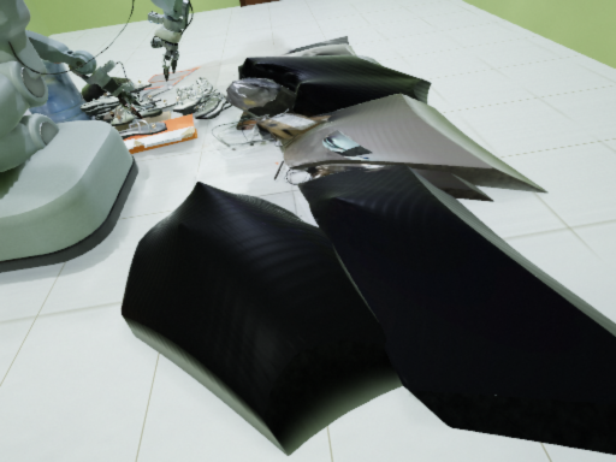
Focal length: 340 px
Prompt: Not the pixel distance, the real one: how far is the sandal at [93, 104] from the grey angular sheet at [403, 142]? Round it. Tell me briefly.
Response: Around 5 feet, point to point.

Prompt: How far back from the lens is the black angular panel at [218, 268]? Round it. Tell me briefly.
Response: Roughly 3 feet from the viewpoint.

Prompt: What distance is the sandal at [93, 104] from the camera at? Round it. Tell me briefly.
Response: 6 feet or so.

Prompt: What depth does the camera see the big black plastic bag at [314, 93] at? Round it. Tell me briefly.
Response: Depth: 5 feet.

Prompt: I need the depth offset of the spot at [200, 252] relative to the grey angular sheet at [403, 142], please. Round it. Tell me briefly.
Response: My estimate is -1 foot.

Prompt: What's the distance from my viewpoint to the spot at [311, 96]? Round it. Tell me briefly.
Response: Depth: 5 feet.

